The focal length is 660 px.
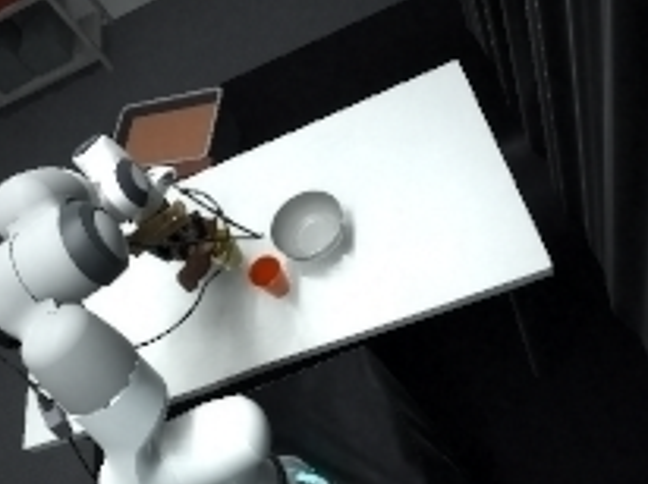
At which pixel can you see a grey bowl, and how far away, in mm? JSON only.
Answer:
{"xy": [294, 234], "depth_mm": 1524}

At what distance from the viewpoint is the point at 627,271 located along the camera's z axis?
163.3cm

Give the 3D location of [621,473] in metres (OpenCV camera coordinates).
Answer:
(0.757, 0.590, 1.739)

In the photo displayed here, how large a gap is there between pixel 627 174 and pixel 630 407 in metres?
0.798

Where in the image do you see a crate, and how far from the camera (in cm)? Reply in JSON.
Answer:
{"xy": [221, 121], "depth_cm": 266.4}

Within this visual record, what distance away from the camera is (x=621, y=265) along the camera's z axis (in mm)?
1634

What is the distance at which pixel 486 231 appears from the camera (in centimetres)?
136.7

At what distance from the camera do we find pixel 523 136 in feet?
7.665

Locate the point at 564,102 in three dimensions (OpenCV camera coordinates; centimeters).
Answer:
(58.4, -34.5, 164.2)

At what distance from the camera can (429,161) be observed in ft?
4.923

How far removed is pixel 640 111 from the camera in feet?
3.680

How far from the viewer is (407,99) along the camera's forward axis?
1.615 m

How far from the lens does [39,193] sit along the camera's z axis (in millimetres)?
814
